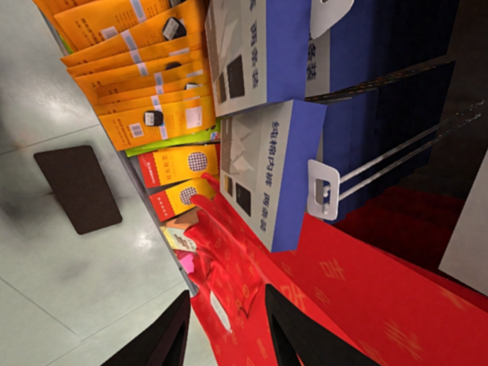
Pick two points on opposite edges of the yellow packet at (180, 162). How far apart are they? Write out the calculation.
Actual size ≈ 9.6 cm
Opposite edges: (179, 150), (183, 180)
Apparent size = sqrt((183 - 179)^2 + (180 - 150)^2) = 30 px
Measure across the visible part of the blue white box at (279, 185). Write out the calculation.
Actual size ≈ 13.8 cm
Opposite edges: (265, 107), (291, 250)
Apparent size = sqrt((291 - 265)^2 + (250 - 107)^2) = 145 px
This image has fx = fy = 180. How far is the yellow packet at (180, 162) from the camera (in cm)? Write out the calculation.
Distance = focal length * actual size / apparent size = 180 * 9.6 / 30 = 57.6 cm
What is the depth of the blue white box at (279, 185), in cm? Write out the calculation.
Distance = focal length * actual size / apparent size = 180 * 13.8 / 145 = 17.1 cm
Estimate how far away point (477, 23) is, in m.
0.203
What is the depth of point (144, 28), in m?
0.336
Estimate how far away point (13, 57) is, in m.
0.464
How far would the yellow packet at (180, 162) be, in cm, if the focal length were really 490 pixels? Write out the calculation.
Distance = focal length * actual size / apparent size = 490 * 9.6 / 30 = 156.8 cm
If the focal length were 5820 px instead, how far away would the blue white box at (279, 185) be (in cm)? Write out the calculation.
Distance = focal length * actual size / apparent size = 5820 * 13.8 / 145 = 553.9 cm
